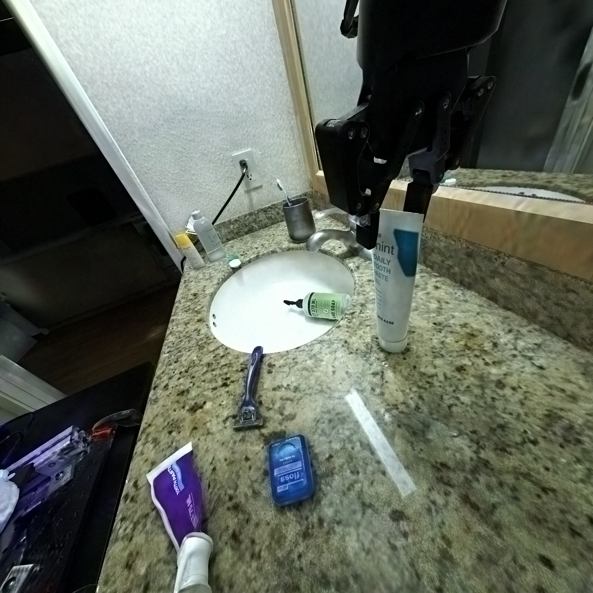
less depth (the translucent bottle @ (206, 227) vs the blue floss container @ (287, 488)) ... the blue floss container
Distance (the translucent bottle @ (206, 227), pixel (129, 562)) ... 67 centimetres
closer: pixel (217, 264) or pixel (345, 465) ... pixel (345, 465)
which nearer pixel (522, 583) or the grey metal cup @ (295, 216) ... pixel (522, 583)
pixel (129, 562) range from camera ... 21 centimetres
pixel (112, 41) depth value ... 57 centimetres
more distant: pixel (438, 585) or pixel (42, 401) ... pixel (42, 401)
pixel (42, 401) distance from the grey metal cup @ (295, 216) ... 147 centimetres
